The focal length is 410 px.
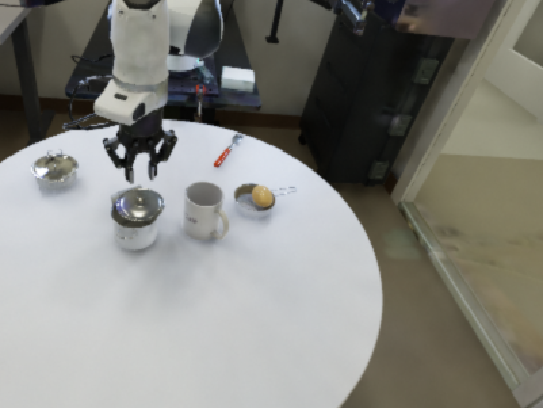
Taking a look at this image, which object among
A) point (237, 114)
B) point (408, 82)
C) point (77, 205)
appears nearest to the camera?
point (77, 205)

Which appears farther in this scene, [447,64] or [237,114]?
[237,114]

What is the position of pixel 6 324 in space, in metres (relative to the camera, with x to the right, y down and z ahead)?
(-0.437, 0.198, 0.639)

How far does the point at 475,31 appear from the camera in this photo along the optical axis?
5.631 feet

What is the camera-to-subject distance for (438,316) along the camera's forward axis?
6.054ft

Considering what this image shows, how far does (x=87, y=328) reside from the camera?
0.669 metres

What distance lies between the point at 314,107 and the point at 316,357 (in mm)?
1869

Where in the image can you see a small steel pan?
(241, 198)

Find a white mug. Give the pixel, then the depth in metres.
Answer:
(202, 194), 0.883 metres

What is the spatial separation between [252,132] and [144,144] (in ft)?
6.462

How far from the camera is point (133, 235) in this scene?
2.547ft

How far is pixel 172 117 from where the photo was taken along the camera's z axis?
4.343ft

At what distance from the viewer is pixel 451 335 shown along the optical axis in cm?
178.8

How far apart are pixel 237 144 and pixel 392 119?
1.145 m

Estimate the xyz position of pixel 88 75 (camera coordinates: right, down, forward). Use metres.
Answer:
(-0.586, -0.411, 1.223)

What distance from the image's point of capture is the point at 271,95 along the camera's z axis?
8.446 ft

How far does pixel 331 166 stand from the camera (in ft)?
7.195

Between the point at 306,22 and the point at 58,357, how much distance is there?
2169 mm

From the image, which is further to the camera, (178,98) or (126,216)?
(178,98)
